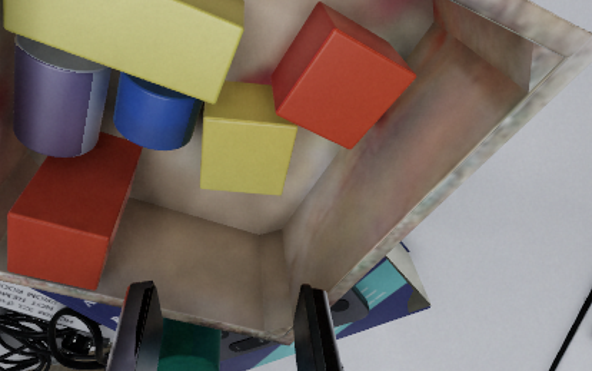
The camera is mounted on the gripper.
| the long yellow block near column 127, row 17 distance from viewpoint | 91 mm |
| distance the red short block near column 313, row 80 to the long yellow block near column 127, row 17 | 52 mm |
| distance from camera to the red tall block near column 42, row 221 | 99 mm |
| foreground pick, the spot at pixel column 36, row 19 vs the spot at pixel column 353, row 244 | the spot at pixel column 36, row 19 |
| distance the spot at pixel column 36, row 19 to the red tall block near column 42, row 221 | 54 mm |
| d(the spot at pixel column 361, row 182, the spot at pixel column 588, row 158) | 178 mm |
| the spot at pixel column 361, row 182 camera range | 139 mm |
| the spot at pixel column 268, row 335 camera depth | 150 mm |
